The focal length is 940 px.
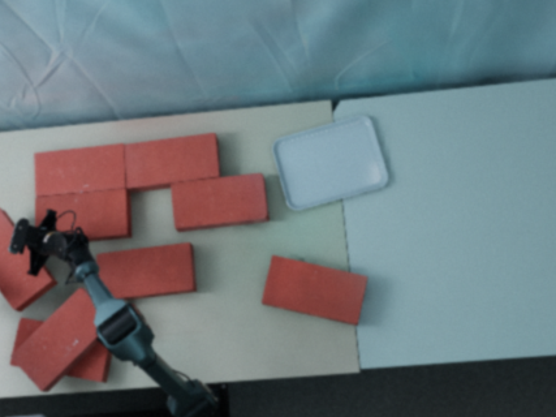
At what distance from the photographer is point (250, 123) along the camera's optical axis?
243.5 centimetres

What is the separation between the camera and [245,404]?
301.8cm

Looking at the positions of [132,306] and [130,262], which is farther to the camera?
[130,262]

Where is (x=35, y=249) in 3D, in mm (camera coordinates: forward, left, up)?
(2203, 574, -97)

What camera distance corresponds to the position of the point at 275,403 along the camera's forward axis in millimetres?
3012

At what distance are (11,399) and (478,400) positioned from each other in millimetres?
1513

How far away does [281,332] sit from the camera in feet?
7.583

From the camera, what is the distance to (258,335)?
231.4 centimetres

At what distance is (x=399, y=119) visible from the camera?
2.406 m

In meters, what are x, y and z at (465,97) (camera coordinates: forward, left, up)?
(2.405, -0.475, 0.282)

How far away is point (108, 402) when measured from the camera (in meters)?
3.052

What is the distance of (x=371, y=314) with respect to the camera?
2.303 meters

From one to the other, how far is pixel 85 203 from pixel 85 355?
0.381 metres

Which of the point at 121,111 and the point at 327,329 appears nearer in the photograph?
the point at 327,329

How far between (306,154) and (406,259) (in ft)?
1.204

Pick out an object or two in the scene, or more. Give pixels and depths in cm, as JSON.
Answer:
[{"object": "red brick", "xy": [155, 162], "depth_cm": 237.9}, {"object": "light blue tray", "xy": [326, 171], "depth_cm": 238.8}]

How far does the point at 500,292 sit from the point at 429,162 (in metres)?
0.364

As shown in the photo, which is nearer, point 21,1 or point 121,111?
point 21,1
